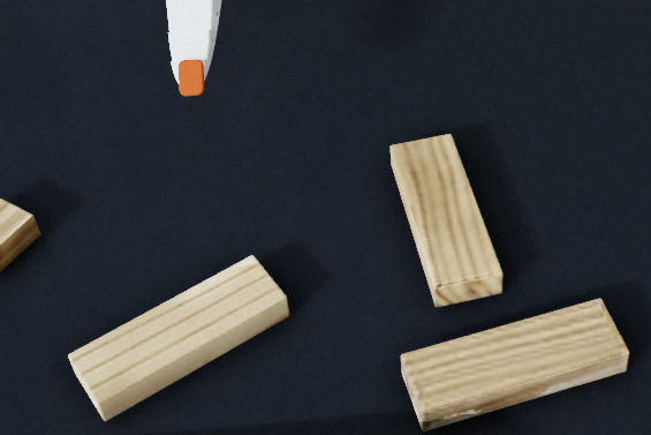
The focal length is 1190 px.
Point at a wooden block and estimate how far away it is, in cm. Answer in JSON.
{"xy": [113, 377], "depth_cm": 34.6}
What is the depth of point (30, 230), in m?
0.394
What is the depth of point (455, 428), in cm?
34.3
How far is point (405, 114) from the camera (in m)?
0.437
